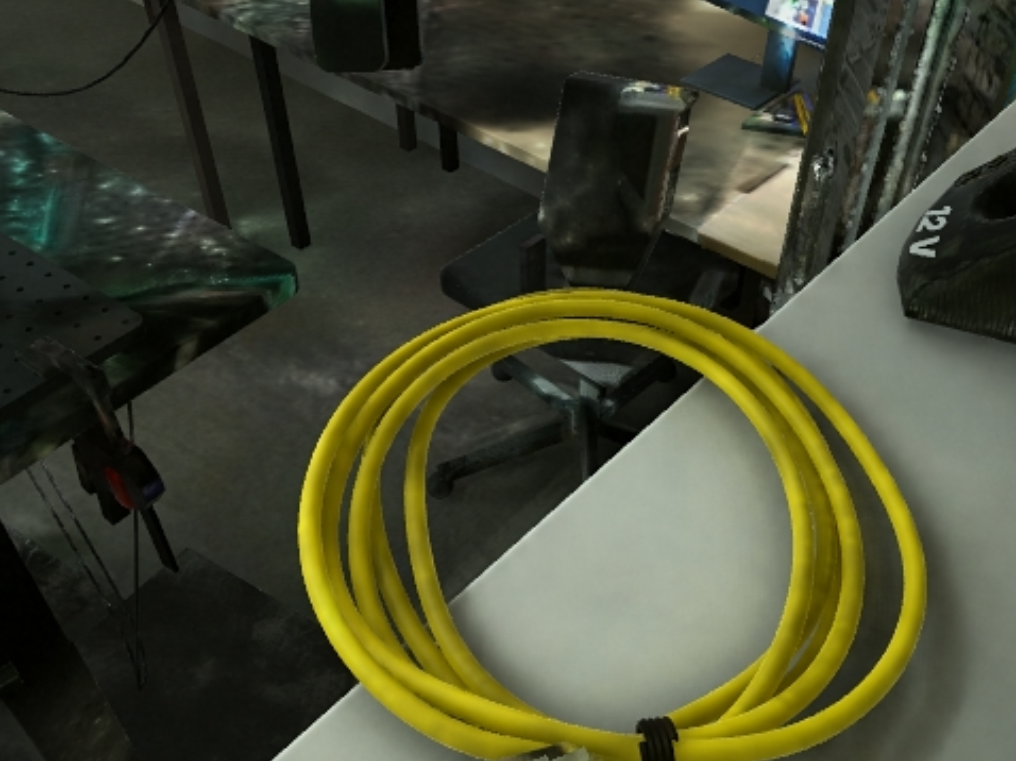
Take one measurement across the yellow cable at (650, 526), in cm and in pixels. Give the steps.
Physical size ~ 15.1 cm
Endpoints: (319, 618), (881, 462)
Size in pixels = sqrt((881 - 319)**2 + (618 - 462)**2) = 583 px
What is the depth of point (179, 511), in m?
1.979
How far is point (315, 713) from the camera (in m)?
1.499
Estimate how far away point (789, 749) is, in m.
0.190
